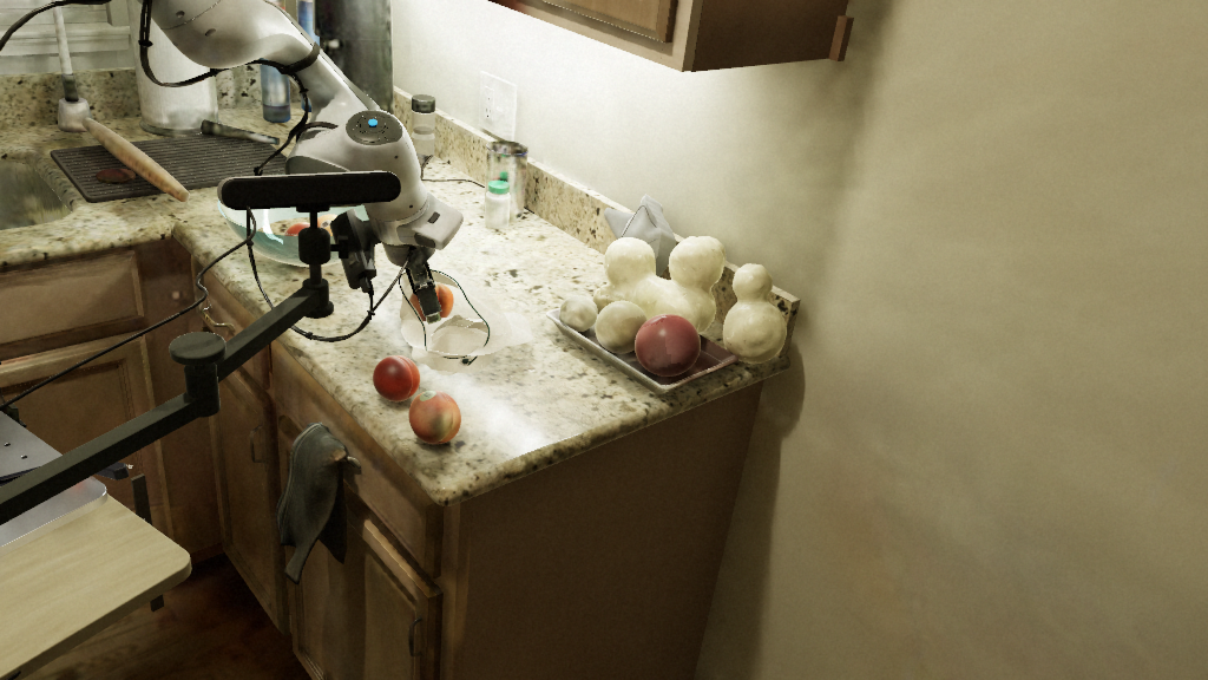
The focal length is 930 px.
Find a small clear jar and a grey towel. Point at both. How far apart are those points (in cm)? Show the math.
Small clear jar: pixel (419, 105), depth ≈ 204.6 cm
Grey towel: pixel (309, 485), depth ≈ 135.6 cm
Offset across the image ≈ 72.6 cm
Depth offset = 204.6 - 135.6 = 69.0 cm
Total distance = sqrt(offset across the image^2 + depth offset^2) = sqrt(72.6^2 + 69.0^2) = 100.2 cm
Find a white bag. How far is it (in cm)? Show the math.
Location: (461, 328)
Edge pixels: (401, 325), (521, 315)
Span in pixels = sqrt((521 - 401)^2 + (325 - 315)^2) = 120 px
Actual span ≈ 19.0 cm
Depth = focal length * actual span / span in pixels = 930 * 19.0 / 120 = 147.2 cm
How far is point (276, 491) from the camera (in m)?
1.730
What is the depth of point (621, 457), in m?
1.403
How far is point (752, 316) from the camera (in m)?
1.425
